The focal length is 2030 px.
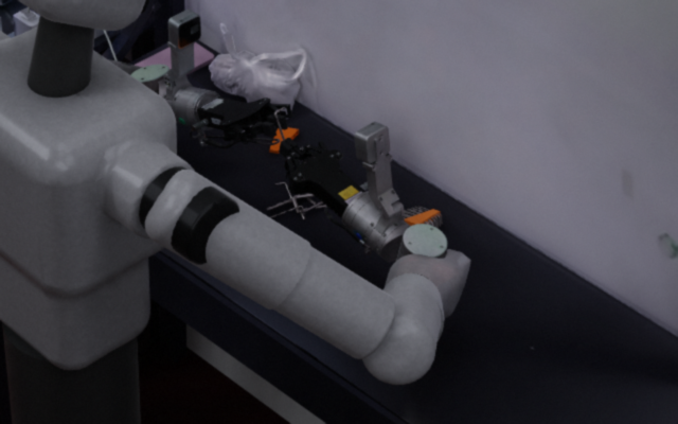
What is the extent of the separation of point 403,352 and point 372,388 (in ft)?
1.249

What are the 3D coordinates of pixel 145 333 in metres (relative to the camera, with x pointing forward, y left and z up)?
(3.766, 0.359, -0.225)

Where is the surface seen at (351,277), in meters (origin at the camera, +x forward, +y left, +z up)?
(2.313, -0.014, -0.074)

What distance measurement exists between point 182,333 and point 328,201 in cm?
107.9

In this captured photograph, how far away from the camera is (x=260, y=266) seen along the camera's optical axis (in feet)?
7.409

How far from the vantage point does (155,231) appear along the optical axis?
2.241 metres

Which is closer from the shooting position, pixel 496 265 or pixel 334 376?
pixel 334 376

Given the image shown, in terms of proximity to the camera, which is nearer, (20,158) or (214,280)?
(20,158)

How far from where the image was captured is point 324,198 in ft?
8.949

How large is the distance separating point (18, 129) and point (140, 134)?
0.450 ft

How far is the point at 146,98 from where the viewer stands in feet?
7.670

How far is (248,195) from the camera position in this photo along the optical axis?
2997 mm

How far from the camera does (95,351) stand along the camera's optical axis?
8.239 feet

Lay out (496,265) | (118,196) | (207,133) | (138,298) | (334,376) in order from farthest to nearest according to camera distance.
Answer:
(207,133), (496,265), (334,376), (138,298), (118,196)

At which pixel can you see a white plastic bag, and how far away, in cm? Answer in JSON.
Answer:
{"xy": [256, 80], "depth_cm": 312.3}

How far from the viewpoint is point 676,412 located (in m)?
2.683

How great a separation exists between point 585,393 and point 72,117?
2.708 ft

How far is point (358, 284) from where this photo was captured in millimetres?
2313
